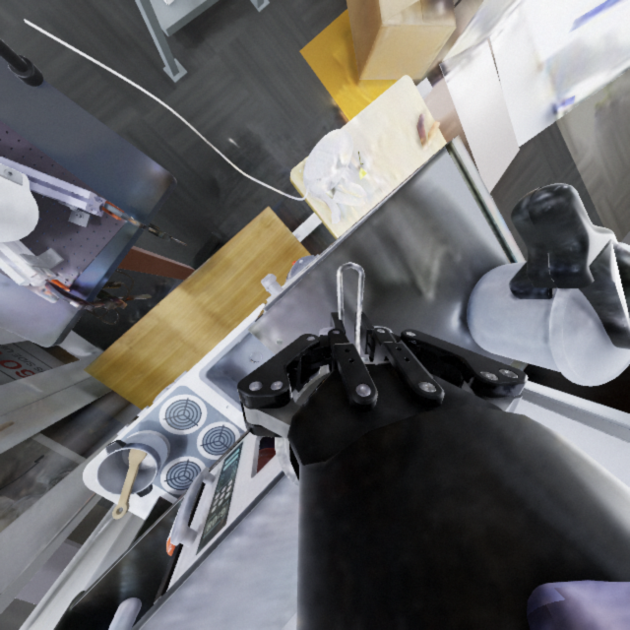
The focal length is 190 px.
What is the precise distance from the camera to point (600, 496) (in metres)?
0.026

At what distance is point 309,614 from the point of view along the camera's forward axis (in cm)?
3.2

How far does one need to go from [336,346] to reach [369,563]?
0.078m

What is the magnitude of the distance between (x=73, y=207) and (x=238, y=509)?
72.7cm

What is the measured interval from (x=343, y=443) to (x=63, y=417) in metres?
1.368

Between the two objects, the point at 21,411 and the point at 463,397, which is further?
the point at 21,411

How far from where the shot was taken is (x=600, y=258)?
14.4 cm

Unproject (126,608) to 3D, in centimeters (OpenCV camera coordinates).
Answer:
(-32.8, 51.1, 32.9)

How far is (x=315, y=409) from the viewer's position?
7.2cm

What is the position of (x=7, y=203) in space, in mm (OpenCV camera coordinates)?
(-628, -228, 387)

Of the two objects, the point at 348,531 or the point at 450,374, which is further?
the point at 450,374

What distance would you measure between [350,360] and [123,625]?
0.637 m

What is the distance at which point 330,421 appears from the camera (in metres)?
0.067

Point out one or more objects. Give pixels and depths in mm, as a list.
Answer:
- large pot (520, 316): 187 mm
- toy microwave (231, 479): 283 mm
- grey pot (115, 473): 482 mm

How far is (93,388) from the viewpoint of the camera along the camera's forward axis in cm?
98.0

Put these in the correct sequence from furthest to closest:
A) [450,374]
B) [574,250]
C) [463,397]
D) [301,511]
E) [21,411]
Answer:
1. [21,411]
2. [574,250]
3. [450,374]
4. [463,397]
5. [301,511]

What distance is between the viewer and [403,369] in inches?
3.33

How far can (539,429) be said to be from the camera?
0.037 m
